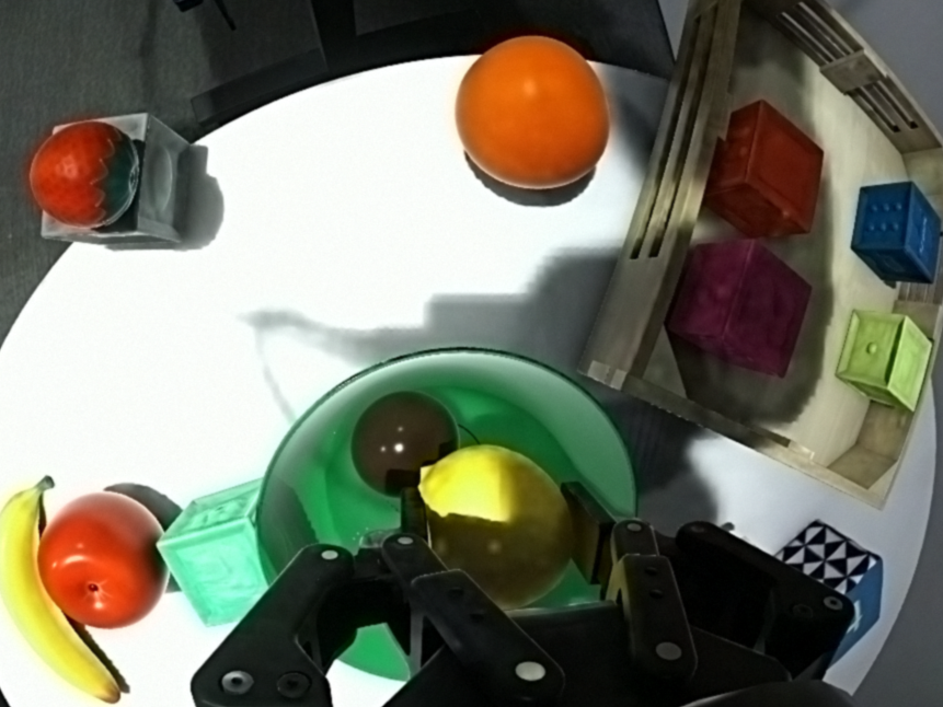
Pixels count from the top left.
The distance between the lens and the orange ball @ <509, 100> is 169 mm.
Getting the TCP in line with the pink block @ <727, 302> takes 130 mm right and 74 mm up.
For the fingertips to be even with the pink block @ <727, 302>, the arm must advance 45 mm.
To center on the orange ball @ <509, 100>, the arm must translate right.
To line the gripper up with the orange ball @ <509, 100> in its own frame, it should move 12 mm right and 151 mm up.
